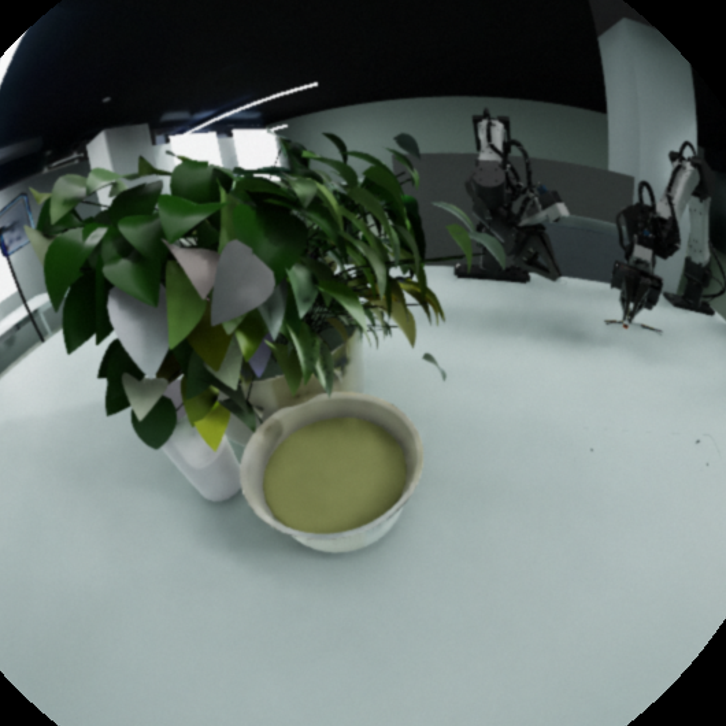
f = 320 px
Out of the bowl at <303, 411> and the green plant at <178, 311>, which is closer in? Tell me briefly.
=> Should be the green plant.
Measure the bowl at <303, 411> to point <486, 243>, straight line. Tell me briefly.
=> ~24 centimetres
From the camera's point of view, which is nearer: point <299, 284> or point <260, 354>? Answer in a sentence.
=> Point <299, 284> is nearer the lens.
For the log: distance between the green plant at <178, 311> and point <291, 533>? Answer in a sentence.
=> I get 17 centimetres.
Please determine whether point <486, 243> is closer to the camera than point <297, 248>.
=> no
